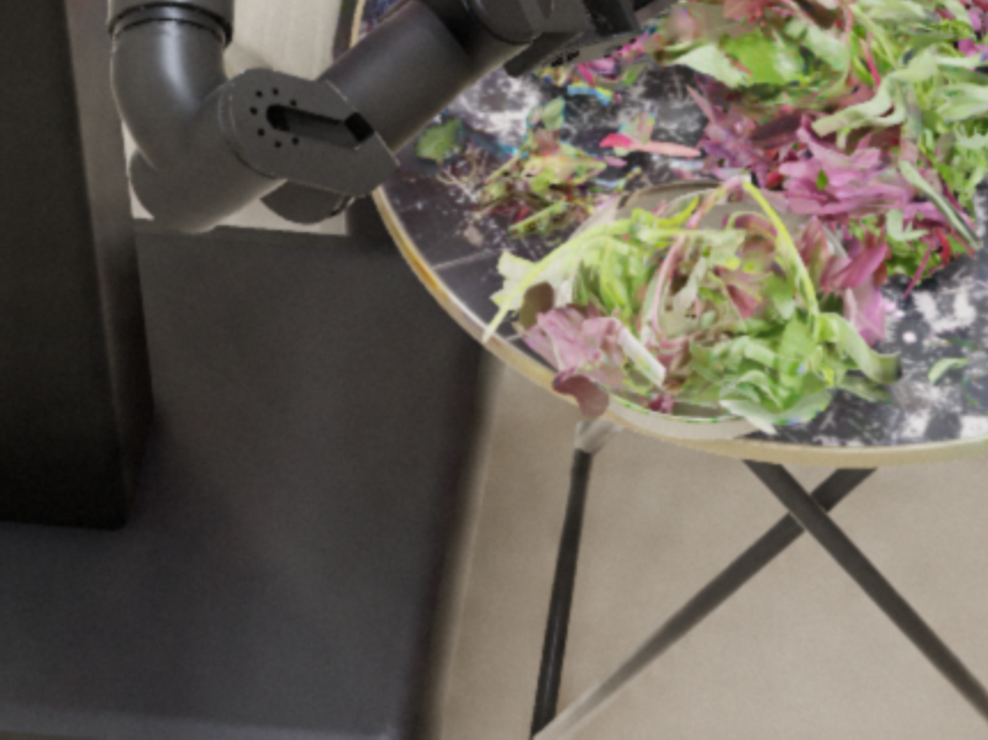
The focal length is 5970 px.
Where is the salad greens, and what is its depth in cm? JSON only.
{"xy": [727, 313], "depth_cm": 446.5}
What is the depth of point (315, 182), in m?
3.950
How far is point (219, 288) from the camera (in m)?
5.234
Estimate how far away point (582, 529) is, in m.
5.316
